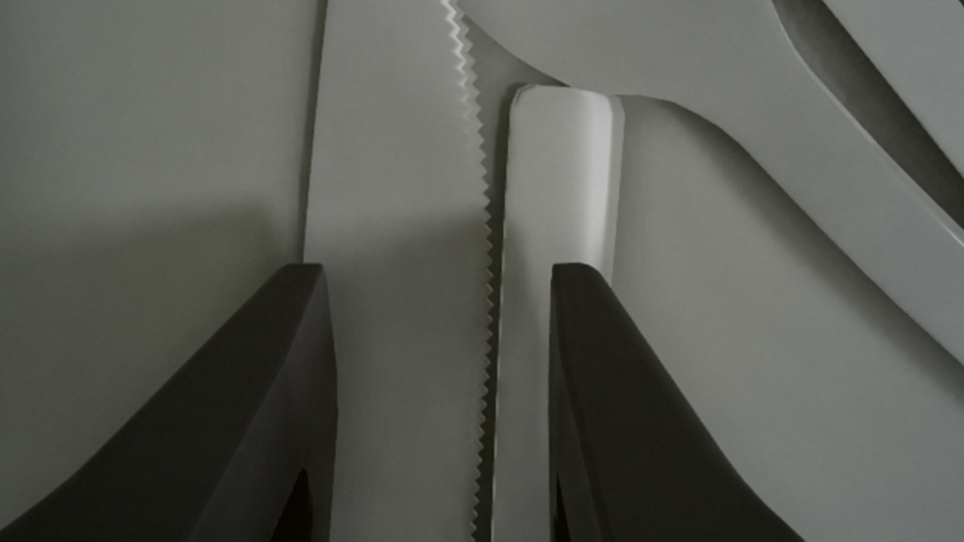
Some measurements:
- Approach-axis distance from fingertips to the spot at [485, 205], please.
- 1.5cm.
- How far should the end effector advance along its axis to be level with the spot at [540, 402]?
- 0.5cm.
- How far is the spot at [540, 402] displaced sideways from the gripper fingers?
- 0.8cm right.
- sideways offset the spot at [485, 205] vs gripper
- 0.3cm right.
